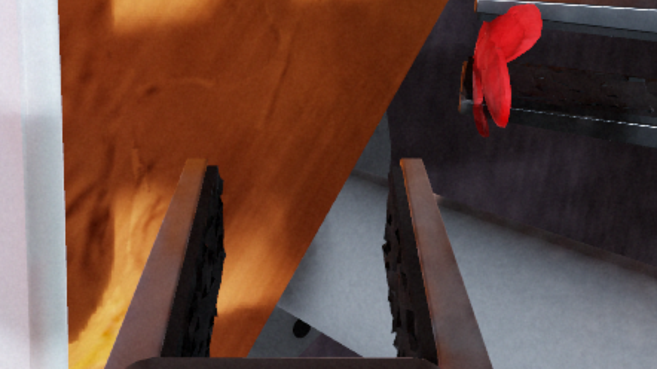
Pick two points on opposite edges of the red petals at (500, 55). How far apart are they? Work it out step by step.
Physical span: about 3.0 cm
Edge pixels: (475, 124), (520, 4)
Span in pixels = sqrt((520 - 475)^2 + (124 - 4)^2) = 128 px
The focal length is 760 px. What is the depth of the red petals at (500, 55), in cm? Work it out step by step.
Distance = focal length * physical span / span in pixels = 760 * 3.0 / 128 = 17.8 cm
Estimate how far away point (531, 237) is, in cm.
56.9
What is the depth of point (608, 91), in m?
0.196
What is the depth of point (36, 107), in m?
0.179
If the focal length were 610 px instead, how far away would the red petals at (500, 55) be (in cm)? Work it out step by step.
Distance = focal length * physical span / span in pixels = 610 * 3.0 / 128 = 14.3 cm
